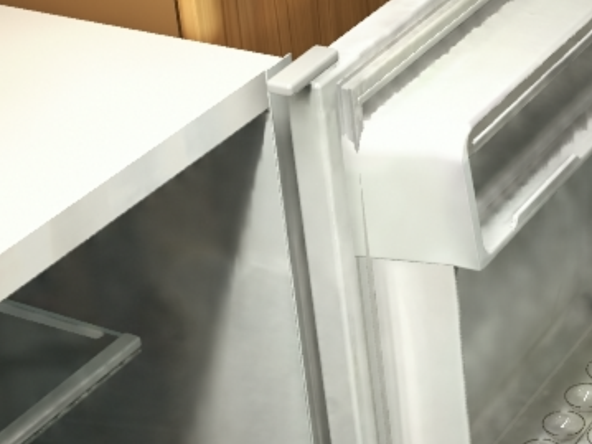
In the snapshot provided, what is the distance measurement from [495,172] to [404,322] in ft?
0.538

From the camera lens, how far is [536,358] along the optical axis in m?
1.876

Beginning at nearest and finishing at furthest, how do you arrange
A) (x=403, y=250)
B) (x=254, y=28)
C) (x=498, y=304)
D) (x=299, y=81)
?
(x=299, y=81) → (x=403, y=250) → (x=254, y=28) → (x=498, y=304)

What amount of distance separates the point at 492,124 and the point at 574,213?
48.3cm

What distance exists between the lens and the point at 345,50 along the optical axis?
4.775ft

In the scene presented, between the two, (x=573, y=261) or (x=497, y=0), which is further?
(x=573, y=261)

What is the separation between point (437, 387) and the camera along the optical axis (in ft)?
5.077

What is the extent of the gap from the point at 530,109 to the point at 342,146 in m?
0.293

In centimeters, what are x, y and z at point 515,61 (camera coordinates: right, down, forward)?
(18.9, -13.8, 151.8)

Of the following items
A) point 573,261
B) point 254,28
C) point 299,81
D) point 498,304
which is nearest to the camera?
point 299,81

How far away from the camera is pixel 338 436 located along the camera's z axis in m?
1.587

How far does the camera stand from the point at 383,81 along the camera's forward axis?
1464mm

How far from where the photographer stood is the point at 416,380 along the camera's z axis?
1.552 meters

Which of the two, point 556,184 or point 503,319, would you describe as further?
point 503,319

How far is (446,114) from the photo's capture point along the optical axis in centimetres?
144.4

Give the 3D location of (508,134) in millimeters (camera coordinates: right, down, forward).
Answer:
(197, -81, 1636)

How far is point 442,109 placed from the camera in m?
1.454

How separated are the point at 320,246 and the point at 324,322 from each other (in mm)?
78

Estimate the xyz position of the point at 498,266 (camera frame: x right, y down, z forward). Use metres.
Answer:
(0.202, 0.044, 1.761)

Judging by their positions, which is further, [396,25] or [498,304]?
[498,304]

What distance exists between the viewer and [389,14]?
59.48 inches

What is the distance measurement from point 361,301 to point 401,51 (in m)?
0.218

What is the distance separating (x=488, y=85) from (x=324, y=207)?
6.85 inches
